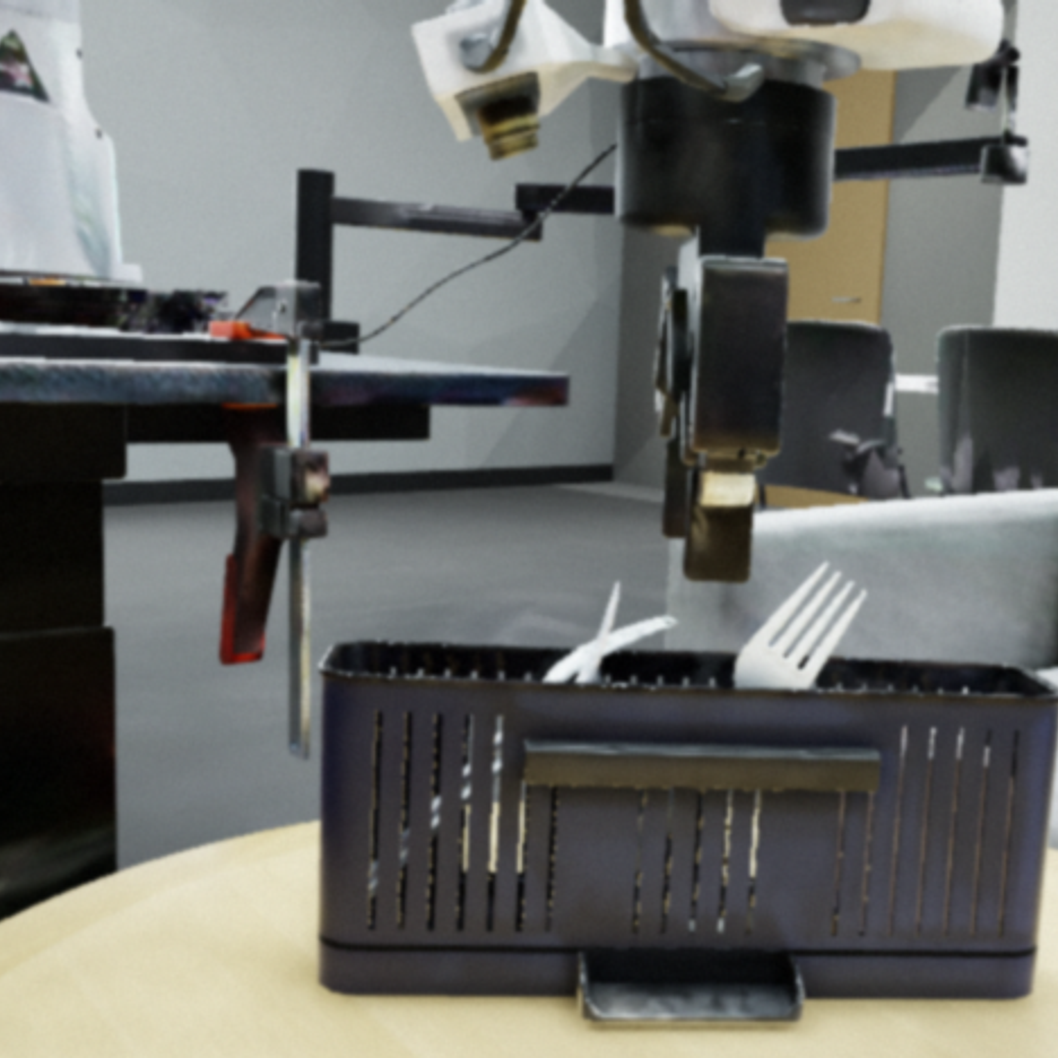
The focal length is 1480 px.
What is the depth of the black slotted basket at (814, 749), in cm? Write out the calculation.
Actual span ≈ 25.2 cm
Edges: (319, 825), (1046, 850)
Span in pixels = sqrt((1046 - 319)^2 + (850 - 825)^2) = 727 px
Depth = focal length * actual span / span in pixels = 1480 * 25.2 / 727 = 51.3 cm
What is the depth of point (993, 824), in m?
0.52
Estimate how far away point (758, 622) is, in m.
1.38
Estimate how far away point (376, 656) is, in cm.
54.6
